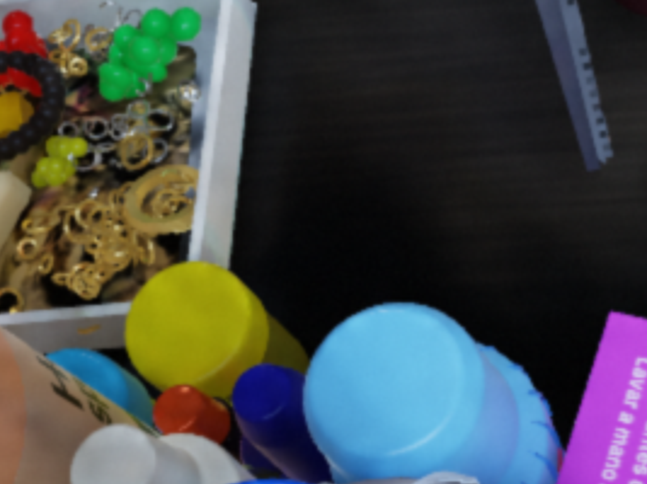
distance camera the point at x=212, y=44
Options: 51 centimeters | 107 centimeters
51 centimeters
Please tell me the depth of the point at x=224, y=160 as seen from the camera.
Options: 79 centimeters | 48 centimeters | 29 centimeters | 17 centimeters
48 centimeters
Estimate the camera's range to the point at x=299, y=209.
Options: 48 centimeters | 86 centimeters | 155 centimeters
48 centimeters
Report the depth value at the point at x=81, y=98.
Options: 52 centimeters | 77 centimeters
52 centimeters
What is the true 3D distance from the point at x=86, y=395 to the point at x=427, y=98?
Options: 14 centimeters | 9 centimeters | 22 centimeters
22 centimeters
Between the point at x=408, y=468 and the point at x=212, y=44, how far is it?
Options: 31 centimeters | 19 centimeters
31 centimeters
Find out if the point at x=86, y=395 is farther than 18 centimeters from the camera
Options: No | Yes
Yes
